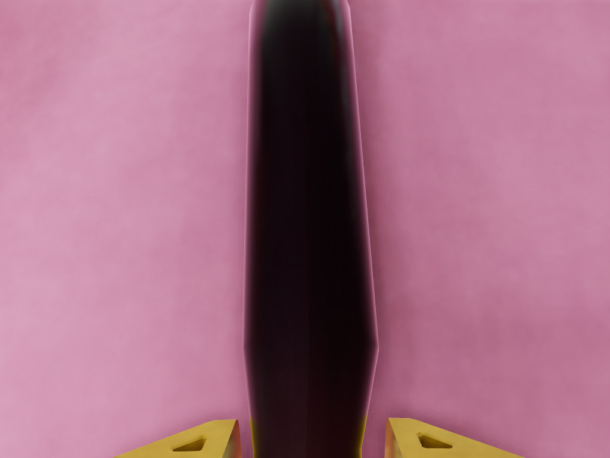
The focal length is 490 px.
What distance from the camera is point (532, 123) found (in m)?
0.13

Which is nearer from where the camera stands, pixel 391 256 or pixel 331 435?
pixel 331 435

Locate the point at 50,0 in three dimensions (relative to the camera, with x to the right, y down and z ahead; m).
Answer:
(-0.082, -0.073, 0.158)

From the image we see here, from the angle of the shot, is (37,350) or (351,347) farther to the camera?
(37,350)

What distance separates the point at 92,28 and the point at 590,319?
161 mm

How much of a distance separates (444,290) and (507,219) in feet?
0.08

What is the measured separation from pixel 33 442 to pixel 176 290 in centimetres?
4.5

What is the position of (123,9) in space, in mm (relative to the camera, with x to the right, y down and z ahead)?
(-57, -69, 155)

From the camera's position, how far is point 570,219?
123 mm

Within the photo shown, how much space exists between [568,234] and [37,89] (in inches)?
6.00

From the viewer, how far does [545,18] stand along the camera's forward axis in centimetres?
14.6

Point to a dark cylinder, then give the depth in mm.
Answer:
(310, 281), 80 mm

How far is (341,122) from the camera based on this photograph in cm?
9.6

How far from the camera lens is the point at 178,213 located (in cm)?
12.8

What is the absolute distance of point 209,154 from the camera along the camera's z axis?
0.13 metres

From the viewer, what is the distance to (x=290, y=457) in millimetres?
73

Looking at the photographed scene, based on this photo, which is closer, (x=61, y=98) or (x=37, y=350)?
(x=37, y=350)

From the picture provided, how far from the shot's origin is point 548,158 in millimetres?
129
